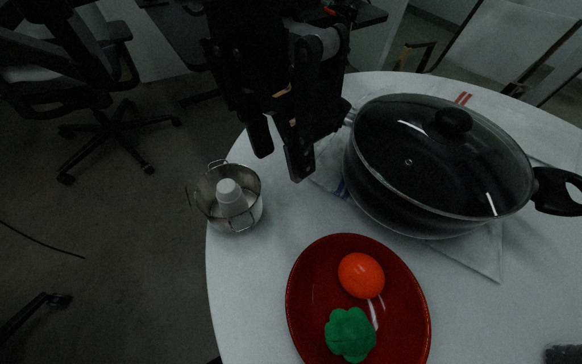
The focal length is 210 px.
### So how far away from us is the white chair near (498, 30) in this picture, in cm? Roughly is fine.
about 108 cm

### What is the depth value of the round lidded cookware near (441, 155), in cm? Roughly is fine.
about 26 cm

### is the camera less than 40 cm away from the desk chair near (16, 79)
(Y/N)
N

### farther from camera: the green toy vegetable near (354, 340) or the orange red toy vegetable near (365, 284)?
the orange red toy vegetable

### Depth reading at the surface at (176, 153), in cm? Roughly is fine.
about 132 cm

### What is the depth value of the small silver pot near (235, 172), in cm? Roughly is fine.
about 34 cm

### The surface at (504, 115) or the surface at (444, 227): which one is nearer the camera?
the surface at (444, 227)

